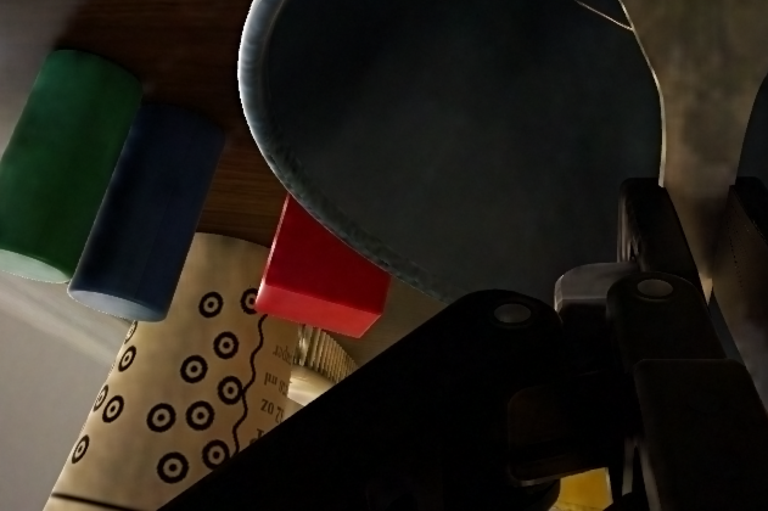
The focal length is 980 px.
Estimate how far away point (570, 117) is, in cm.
20.1
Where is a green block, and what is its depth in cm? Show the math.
Location: (66, 147)
Opposite edges: (15, 274), (99, 56)
Size in pixels = √((99 - 15)² + (274 - 56)²) = 234 px
Real size ≈ 6.4 cm
Depth = focal length × real size / size in pixels = 980 × 6.4 / 234 = 26.8 cm
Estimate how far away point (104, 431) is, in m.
0.362
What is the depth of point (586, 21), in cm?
20.2
